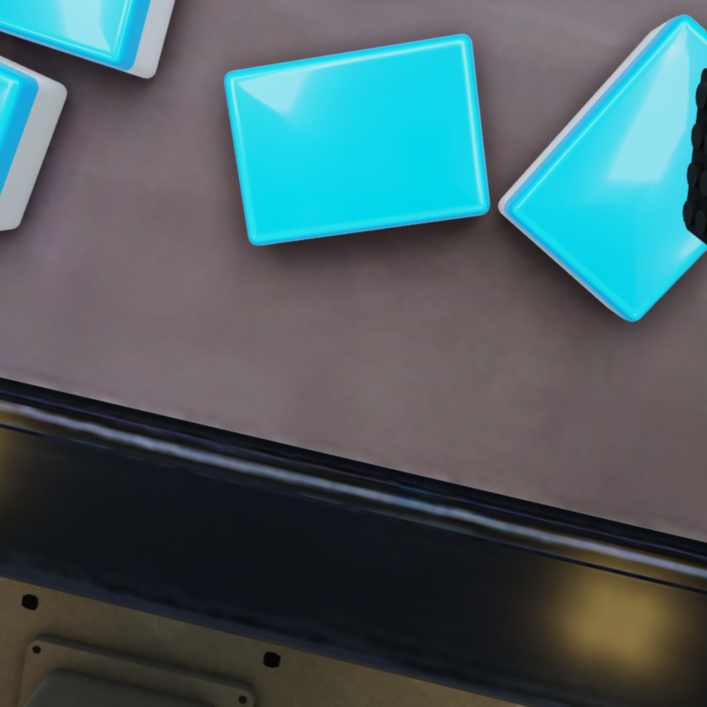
jaws-to-surface at [529, 203] translation:
Right by 0.046 m, down by 0.024 m, forward by 0.052 m.
distance from fingertips to the surface at [247, 121]:
0.066 m.
